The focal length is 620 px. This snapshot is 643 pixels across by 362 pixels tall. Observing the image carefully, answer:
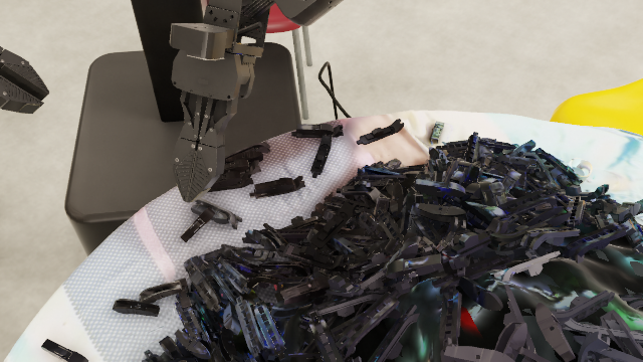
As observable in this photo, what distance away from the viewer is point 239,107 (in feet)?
5.440

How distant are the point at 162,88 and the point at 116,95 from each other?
0.221 m

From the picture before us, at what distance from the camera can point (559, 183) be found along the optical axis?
2.833ft

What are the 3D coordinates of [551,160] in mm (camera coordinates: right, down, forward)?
(323, -29, 879)

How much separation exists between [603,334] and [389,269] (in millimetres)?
184

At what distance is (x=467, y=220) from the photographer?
2.087ft

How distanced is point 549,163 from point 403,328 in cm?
45.9

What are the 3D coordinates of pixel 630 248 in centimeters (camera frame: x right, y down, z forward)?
(31.0, 6.8, 62.8)

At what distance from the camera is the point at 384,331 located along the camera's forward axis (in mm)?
577

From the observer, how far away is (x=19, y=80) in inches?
33.01

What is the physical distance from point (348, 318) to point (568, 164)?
17.79 inches

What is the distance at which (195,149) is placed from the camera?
74.5 centimetres

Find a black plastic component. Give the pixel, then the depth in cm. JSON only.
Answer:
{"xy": [280, 182], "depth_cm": 84.9}

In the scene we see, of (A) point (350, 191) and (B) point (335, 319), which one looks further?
(A) point (350, 191)

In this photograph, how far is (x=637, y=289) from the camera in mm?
571

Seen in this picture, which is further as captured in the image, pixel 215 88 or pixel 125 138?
pixel 125 138

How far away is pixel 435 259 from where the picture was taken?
1.827 ft

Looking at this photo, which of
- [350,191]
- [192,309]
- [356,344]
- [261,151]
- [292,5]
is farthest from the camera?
[261,151]
